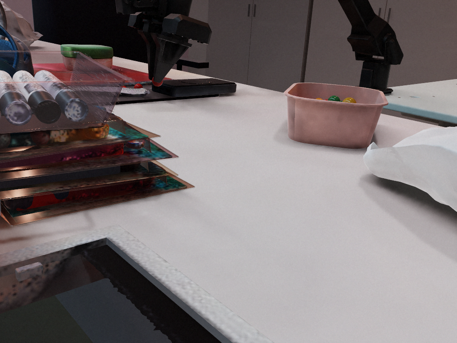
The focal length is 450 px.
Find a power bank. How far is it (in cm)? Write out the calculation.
Position in the image: (188, 86)
Opposite edges: (151, 89), (236, 85)
Size in pixels = sqrt((236 - 151)^2 + (89 - 85)^2) = 85 px
Real size: about 15.2 cm
Depth = focal length * real size / size in pixels = 450 * 15.2 / 85 = 80.5 cm
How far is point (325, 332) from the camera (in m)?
0.203
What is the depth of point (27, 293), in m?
0.247
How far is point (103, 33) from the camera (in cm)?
194.5
